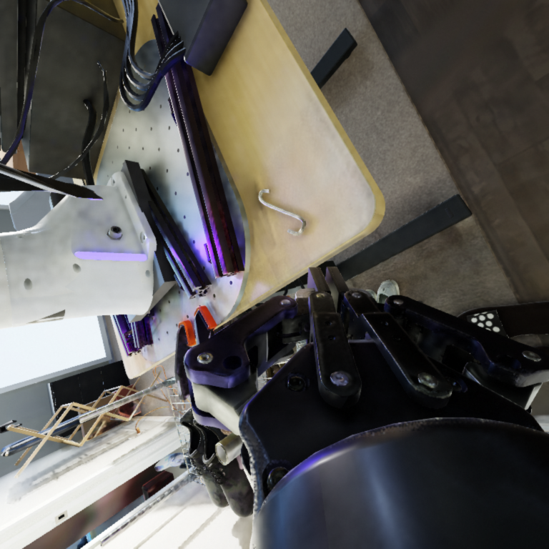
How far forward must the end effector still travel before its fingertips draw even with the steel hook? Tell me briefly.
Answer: 9.4 centimeters along the approach axis.
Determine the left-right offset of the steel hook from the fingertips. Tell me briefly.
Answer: About 2.6 centimeters to the left, I think.
